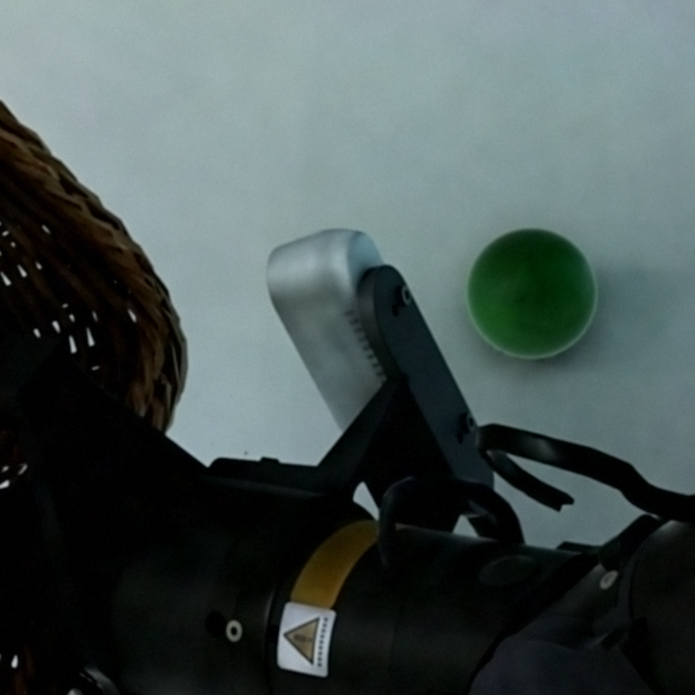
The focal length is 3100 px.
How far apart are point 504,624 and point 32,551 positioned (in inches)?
5.75

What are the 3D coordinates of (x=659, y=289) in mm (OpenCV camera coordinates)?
(108, -20, 1076)

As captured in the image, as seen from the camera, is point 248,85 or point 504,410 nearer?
point 504,410

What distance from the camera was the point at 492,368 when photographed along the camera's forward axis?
105.3 cm

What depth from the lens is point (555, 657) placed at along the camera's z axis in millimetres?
667

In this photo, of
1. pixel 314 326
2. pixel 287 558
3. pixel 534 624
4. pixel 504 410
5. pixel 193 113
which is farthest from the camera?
pixel 193 113

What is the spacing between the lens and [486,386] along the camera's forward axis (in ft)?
3.44

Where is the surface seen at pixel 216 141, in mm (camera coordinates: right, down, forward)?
(-47, -73, 1104)

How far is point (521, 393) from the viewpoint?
1.05 meters

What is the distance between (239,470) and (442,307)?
0.29m

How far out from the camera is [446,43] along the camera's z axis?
44.75 inches

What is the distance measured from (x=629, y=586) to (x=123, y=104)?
19.29 inches

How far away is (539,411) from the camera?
1043mm

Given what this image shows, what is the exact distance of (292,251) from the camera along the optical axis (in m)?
0.79

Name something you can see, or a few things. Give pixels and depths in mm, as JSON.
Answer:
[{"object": "green ball", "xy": [509, 284], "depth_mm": 1024}]

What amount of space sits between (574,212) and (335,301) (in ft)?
1.05

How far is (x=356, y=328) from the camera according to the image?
0.79 meters
